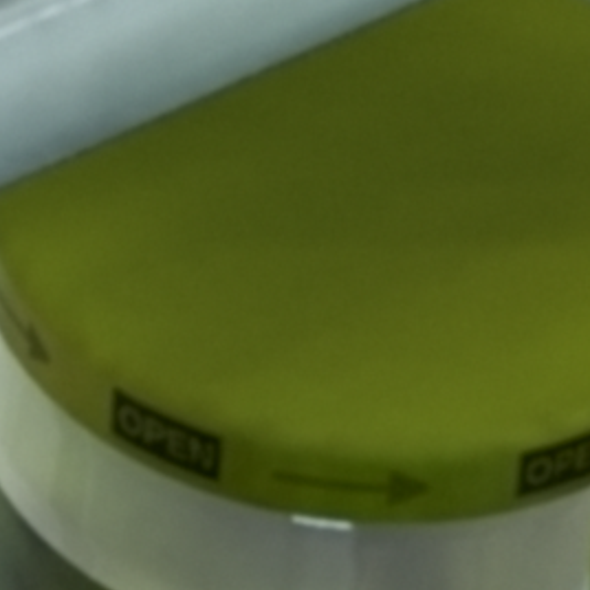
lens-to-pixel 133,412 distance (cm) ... 55
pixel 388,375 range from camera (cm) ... 55
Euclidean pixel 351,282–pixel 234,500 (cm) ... 3
